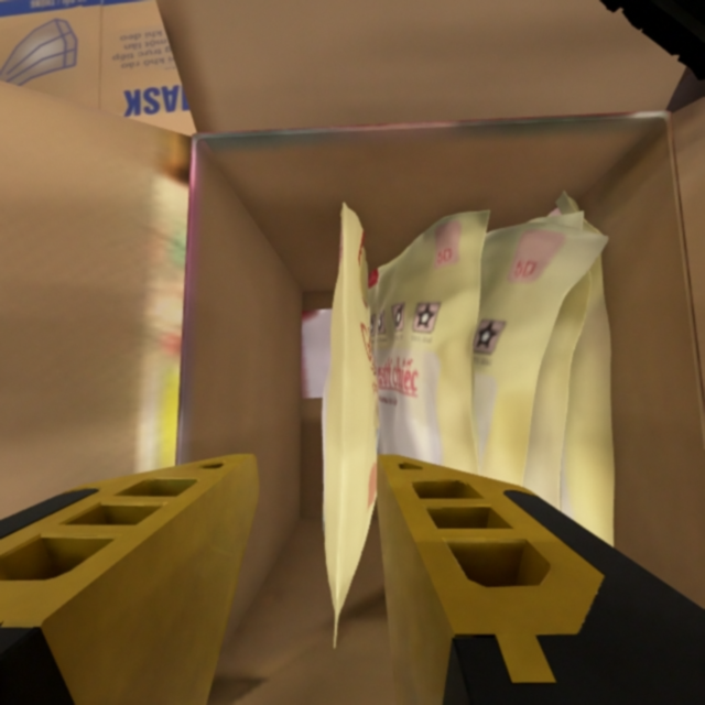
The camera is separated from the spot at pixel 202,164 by 5.3 inches.
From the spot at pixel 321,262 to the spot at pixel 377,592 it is 8.3 inches.
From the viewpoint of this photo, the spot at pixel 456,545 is 1.9 inches away.
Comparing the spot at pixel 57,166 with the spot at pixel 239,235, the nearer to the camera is the spot at pixel 57,166.
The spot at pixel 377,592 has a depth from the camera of 7.6 inches.
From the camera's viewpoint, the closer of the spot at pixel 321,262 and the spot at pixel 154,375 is the spot at pixel 154,375.
